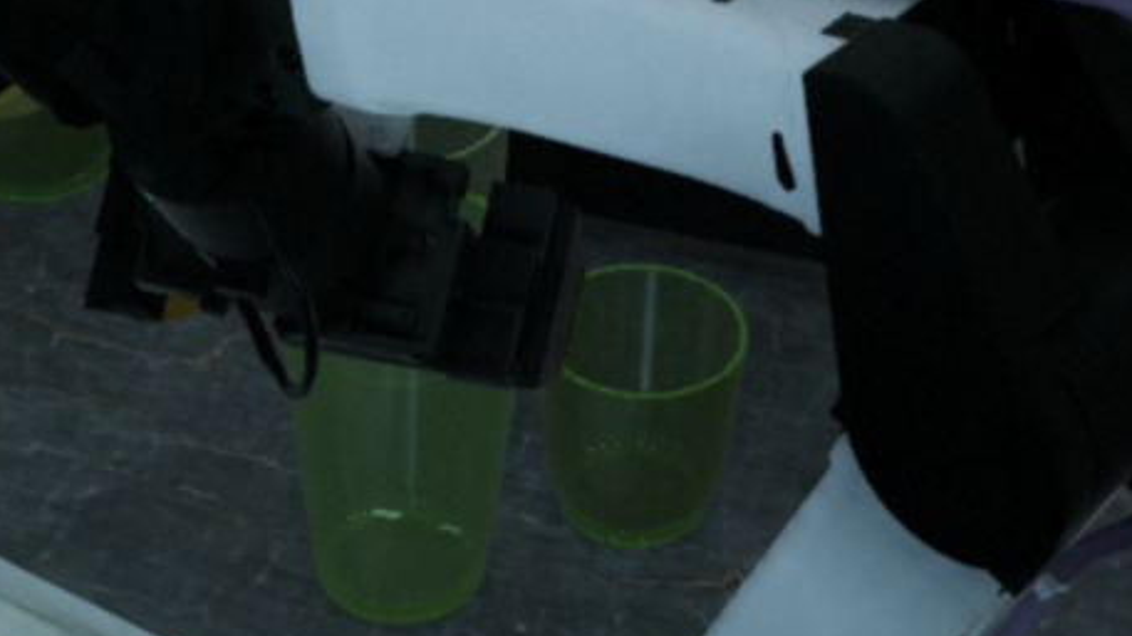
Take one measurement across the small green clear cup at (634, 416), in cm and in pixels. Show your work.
True size ≈ 10.0 cm
Endpoints: (611, 544), (662, 267)
Size in the image = √((662 − 611)² + (544 − 267)²) = 282 px
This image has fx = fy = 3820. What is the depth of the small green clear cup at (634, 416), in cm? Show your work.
Distance = focal length × true size ÷ size in the image = 3820 × 10.0 ÷ 282 = 135.5 cm
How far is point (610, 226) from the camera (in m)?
1.515
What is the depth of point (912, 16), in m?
0.875
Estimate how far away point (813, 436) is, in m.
1.416
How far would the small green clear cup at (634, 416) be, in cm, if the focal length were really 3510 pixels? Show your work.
Distance = focal length × true size ÷ size in the image = 3510 × 10.0 ÷ 282 = 124.5 cm
